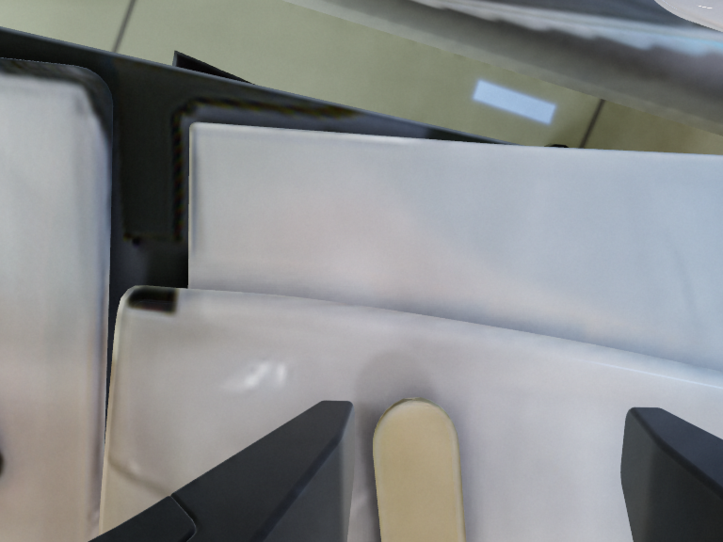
Relative to the gripper, how far over to the left or right is the wooden stirring stick near (x=409, y=434) (inches)? Format: JSON Use signs: + is right.
Answer: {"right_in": -0.4}
How far forward must the end effector still travel before its fingertips draw level with the wooden stirring stick near (x=409, y=434) (inches)? Format: JSON
Answer: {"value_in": 0.9}
What lateral and vertical jog brings the TCP onto the line toward pixel (x=409, y=312) (inches)? Format: JSON Use signs: + is right and down.
Answer: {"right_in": -0.5, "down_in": 0.0}
